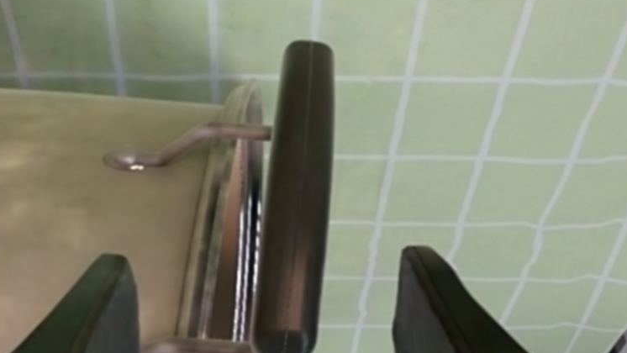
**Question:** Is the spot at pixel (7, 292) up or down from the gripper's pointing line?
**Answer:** You'd move down.

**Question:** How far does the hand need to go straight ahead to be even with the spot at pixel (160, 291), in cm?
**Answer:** Around 4.0 cm forward.

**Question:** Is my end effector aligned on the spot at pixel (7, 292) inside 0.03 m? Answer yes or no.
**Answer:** No

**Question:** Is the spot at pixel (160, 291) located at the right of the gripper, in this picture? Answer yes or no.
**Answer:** No

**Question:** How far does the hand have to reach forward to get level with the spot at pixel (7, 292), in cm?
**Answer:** About 4.1 cm along the axis.

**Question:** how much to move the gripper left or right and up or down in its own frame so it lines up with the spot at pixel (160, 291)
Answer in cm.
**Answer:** It's 2.5 cm left and 3.1 cm down.

